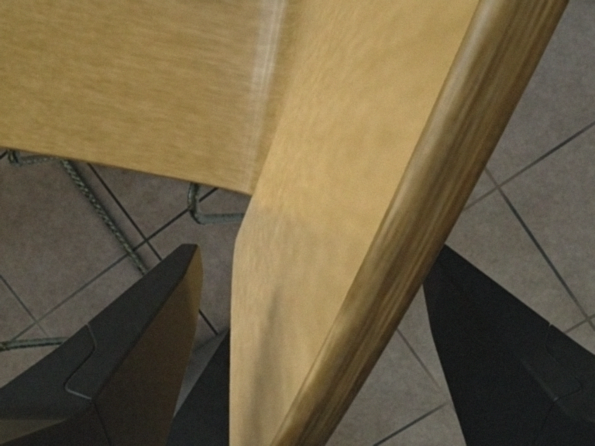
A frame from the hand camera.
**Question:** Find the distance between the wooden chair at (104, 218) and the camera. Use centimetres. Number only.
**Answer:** 91.5

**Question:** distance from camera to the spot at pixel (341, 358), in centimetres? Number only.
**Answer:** 6.9

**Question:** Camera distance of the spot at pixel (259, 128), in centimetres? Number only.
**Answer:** 44.5

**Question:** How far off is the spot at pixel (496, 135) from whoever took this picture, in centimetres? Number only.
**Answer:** 5.4

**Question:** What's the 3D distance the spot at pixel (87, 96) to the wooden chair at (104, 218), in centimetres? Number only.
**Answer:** 51.1

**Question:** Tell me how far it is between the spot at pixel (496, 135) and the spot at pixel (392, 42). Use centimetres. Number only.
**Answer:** 3.6

